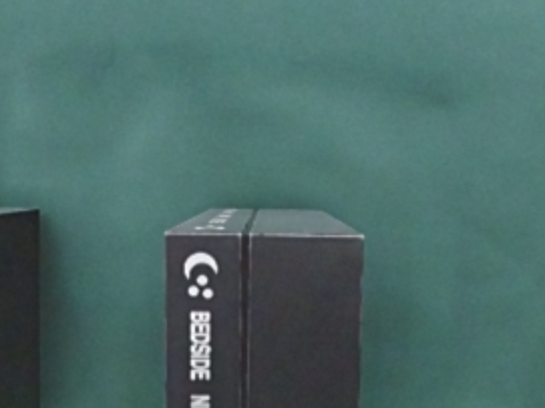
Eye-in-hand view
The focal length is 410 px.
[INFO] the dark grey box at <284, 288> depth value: 11 centimetres
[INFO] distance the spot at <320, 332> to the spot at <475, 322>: 13 centimetres
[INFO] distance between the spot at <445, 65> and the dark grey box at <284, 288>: 15 centimetres
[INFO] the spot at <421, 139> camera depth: 20 centimetres
